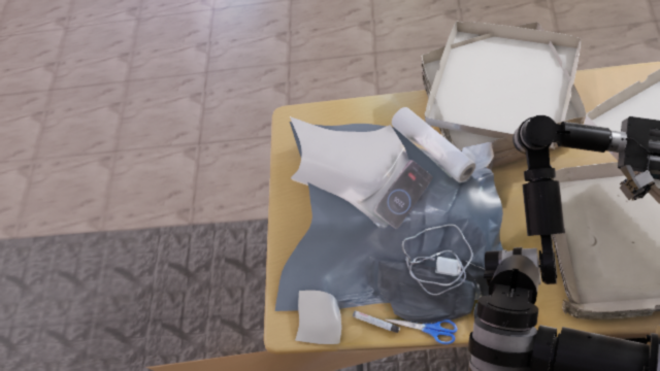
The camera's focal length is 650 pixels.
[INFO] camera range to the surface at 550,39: 5.8 ft
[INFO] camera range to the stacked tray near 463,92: 5.8 ft
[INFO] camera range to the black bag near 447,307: 5.2 ft
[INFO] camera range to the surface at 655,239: 5.2 ft
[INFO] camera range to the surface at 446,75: 5.9 ft
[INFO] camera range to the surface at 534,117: 4.2 ft
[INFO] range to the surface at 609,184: 5.5 ft
